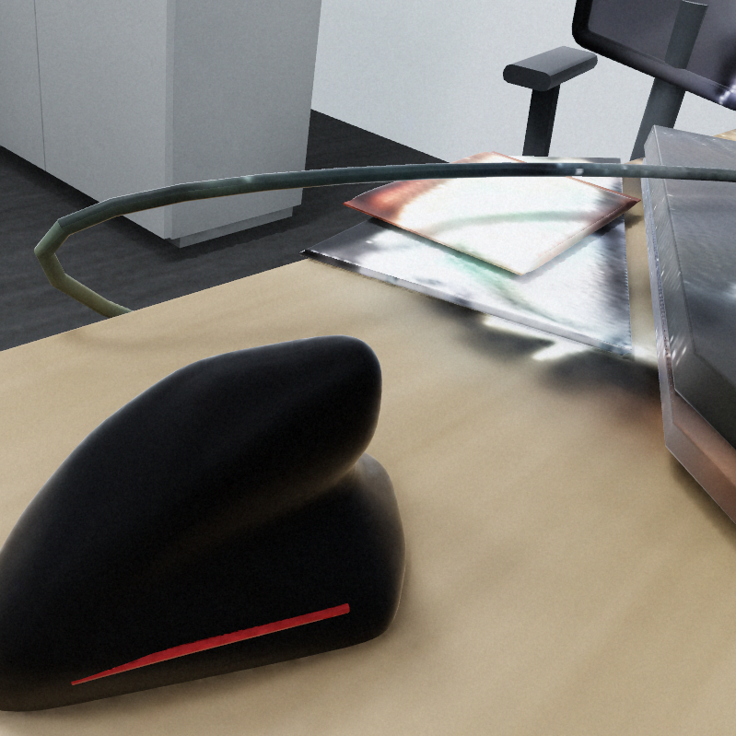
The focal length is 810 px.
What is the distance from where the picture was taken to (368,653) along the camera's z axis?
17.9 cm

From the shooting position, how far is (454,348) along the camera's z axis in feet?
0.980

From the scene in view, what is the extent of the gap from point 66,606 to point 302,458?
49 millimetres

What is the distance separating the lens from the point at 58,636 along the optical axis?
14.7 centimetres

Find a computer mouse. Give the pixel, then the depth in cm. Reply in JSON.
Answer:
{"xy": [254, 563], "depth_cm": 16.3}

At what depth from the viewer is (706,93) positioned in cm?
97.2

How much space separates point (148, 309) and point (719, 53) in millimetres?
910

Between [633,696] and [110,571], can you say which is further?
[633,696]

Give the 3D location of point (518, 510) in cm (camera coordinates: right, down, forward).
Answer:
(4.2, 4.0, 22.6)

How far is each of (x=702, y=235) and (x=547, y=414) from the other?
12.9 centimetres

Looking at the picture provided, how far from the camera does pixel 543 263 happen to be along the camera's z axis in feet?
1.180

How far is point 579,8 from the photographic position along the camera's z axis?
3.291 feet

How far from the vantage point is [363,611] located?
7.00 inches

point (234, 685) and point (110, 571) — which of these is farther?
point (234, 685)

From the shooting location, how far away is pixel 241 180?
273 millimetres

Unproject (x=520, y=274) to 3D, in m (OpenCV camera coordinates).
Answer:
(0.066, -0.040, 0.343)

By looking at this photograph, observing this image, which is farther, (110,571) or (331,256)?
(331,256)

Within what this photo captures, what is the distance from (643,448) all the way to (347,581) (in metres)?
0.127
